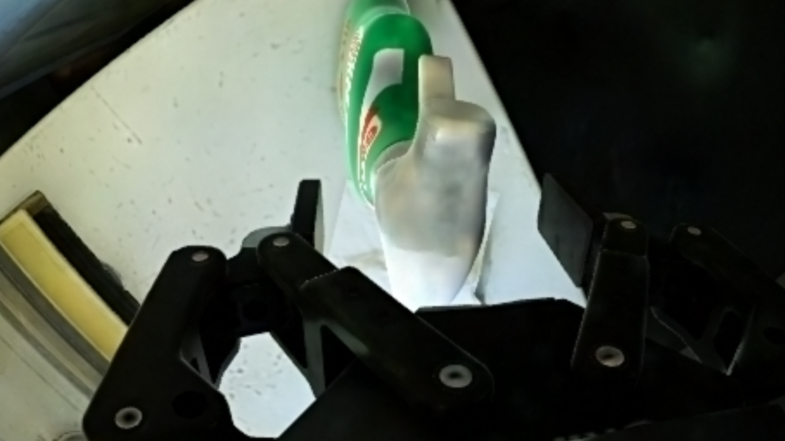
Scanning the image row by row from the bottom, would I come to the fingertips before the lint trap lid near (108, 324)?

Nope

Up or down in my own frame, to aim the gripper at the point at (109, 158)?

Down

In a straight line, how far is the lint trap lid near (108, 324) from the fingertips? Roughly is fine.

43 cm

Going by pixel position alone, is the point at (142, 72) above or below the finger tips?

Above

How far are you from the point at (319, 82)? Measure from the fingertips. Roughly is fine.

24 cm

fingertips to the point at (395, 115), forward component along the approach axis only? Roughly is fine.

7 cm

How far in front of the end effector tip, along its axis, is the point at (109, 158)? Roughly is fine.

23 cm

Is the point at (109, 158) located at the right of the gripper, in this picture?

Nope

